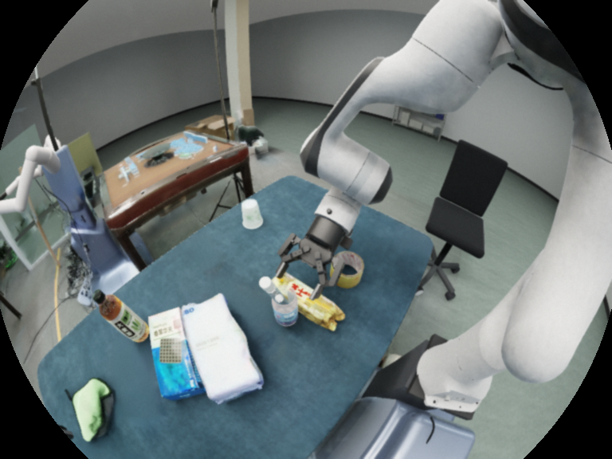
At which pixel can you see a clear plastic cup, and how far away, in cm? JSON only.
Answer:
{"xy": [283, 311], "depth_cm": 42.9}

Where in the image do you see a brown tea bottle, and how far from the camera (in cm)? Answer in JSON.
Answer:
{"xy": [112, 307], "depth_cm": 32.6}

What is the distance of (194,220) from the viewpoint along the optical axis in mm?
1898

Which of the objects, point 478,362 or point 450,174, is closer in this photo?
point 478,362

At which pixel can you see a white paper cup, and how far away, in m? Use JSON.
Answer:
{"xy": [250, 214], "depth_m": 0.707}

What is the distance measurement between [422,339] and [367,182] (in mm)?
1257

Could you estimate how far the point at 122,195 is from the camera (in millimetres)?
925

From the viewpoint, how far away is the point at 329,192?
0.46m

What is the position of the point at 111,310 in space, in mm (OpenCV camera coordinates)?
(-430, 179, 320)

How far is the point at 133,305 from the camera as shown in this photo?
1.586 feet

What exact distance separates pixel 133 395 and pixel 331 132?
0.73 meters

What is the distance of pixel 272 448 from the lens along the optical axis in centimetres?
27.5

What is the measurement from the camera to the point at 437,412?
1.879 ft

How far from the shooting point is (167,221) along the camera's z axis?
1883 millimetres

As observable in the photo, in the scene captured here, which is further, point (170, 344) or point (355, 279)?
point (355, 279)

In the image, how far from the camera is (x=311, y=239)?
46.8 centimetres

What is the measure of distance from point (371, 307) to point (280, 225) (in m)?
0.41

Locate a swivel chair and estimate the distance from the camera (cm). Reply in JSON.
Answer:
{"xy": [472, 170], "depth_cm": 115.0}

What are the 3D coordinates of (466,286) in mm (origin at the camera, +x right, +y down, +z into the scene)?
(1300, 461, 1388)

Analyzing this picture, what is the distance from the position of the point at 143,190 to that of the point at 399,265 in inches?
50.09

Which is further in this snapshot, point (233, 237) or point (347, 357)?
point (233, 237)
